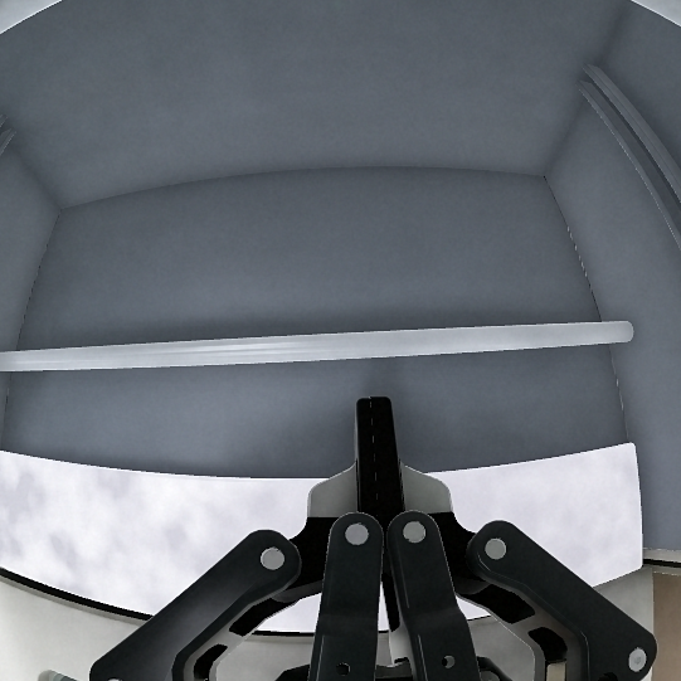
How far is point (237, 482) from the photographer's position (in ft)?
0.366

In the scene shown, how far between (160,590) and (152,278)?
0.401ft

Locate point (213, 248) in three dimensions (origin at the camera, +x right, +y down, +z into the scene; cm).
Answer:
(-5.4, -3.9, 15.2)

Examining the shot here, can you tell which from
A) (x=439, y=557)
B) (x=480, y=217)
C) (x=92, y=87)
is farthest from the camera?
(x=480, y=217)

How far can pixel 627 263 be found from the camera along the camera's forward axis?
11.8 cm

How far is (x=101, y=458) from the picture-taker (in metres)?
0.119

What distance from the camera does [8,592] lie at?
9.6 centimetres

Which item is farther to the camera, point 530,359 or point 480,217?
point 480,217

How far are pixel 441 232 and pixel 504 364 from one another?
0.062 m

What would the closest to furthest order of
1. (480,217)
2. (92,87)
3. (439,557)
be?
1. (439,557)
2. (92,87)
3. (480,217)

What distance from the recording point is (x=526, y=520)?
0.345 feet

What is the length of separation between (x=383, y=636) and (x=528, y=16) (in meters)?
0.229

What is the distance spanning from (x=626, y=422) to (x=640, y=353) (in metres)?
0.029

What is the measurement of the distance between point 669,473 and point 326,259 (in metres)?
0.157

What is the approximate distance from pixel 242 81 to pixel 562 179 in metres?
0.154

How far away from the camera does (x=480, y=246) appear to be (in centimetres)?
15.2

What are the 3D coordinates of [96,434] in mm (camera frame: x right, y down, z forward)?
(-94, 36, 122)

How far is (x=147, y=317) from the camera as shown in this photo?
0.461ft

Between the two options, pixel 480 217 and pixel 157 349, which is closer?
pixel 157 349

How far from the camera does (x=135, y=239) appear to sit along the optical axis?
6.14 inches

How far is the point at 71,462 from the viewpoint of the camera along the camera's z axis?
0.386 ft

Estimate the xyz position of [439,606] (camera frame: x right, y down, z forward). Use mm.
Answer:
(20, 53, 61)
